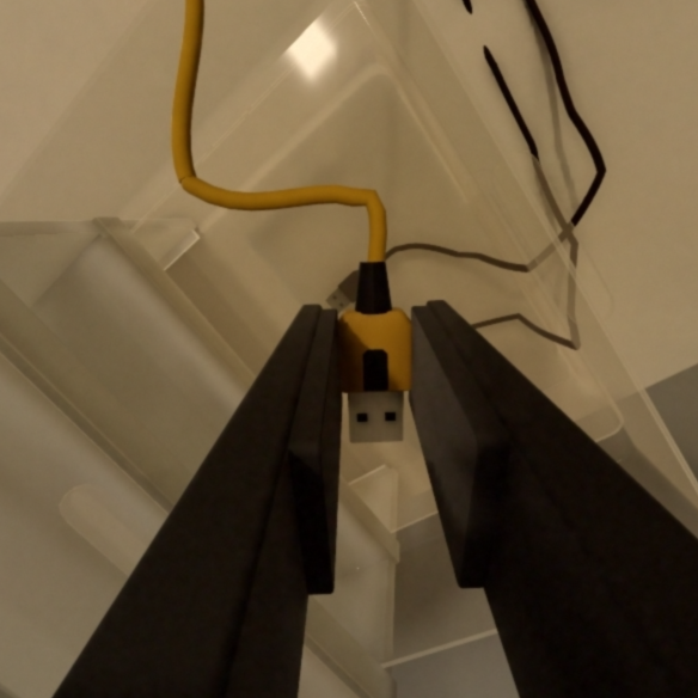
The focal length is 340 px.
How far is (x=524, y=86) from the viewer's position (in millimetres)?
167

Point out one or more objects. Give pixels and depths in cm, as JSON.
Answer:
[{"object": "yellow lead plug", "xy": [379, 391], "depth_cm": 7.2}, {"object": "black usb cable", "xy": [592, 146], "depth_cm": 13.8}]

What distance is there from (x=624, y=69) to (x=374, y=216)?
0.641 feet

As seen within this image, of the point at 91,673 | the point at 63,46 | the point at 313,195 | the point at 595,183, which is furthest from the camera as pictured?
the point at 63,46

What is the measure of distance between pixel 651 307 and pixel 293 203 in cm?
23.0

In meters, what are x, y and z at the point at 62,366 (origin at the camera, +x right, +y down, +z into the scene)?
(-0.086, 0.005, 0.107)

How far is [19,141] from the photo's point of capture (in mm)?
219

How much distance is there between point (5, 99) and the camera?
0.692 feet

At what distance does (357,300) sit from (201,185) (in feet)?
0.12

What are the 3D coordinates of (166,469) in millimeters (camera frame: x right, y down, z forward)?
(-59, 39, 116)

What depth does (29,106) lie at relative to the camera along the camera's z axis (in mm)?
210

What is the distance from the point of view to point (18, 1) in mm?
190

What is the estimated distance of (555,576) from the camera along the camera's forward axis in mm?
25

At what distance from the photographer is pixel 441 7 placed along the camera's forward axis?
0.530 ft

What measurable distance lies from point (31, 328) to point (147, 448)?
0.05 meters

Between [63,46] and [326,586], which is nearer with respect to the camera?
[326,586]

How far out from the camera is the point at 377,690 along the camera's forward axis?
138 millimetres

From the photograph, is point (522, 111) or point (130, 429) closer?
point (130, 429)
